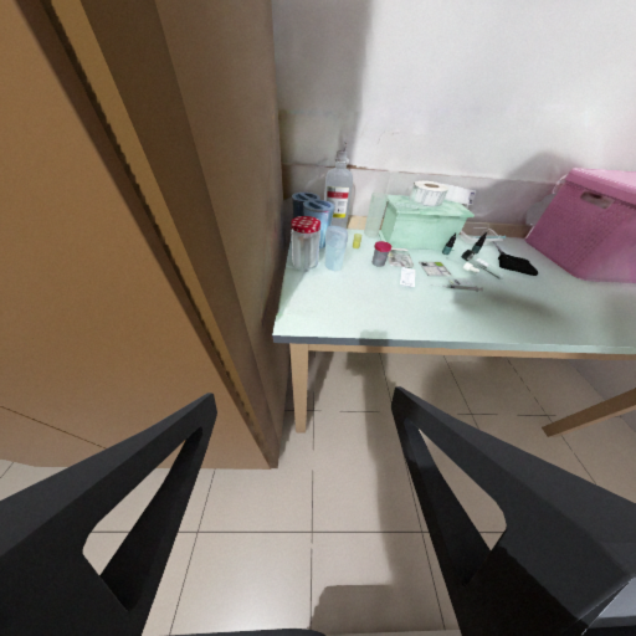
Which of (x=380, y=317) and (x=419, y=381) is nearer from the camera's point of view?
(x=380, y=317)

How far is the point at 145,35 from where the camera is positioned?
0.138m

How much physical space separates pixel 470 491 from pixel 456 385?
48.6 cm

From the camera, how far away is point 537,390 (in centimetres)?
120.9

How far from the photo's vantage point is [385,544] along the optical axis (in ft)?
2.499

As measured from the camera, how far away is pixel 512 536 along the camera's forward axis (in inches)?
1.94

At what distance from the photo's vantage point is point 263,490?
84.9cm

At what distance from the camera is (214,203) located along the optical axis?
0.240 metres

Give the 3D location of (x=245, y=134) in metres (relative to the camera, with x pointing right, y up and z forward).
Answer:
(-0.113, 0.284, 0.336)

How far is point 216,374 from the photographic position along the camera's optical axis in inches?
12.33

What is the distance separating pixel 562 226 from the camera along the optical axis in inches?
27.32

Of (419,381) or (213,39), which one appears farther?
(419,381)

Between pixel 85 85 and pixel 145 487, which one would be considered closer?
pixel 85 85

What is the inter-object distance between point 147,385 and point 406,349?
532mm

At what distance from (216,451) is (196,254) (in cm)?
64.5

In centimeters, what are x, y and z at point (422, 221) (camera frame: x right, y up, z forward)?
(32.2, 29.5, 66.5)

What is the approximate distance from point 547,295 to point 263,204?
2.534 feet

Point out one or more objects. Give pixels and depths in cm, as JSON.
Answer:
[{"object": "glass jar", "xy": [301, 260], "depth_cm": 58.7}, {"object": "mint green box", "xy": [410, 232], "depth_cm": 69.0}, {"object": "pink basket", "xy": [580, 230], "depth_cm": 64.6}, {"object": "black pouch", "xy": [509, 265], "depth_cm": 66.2}]
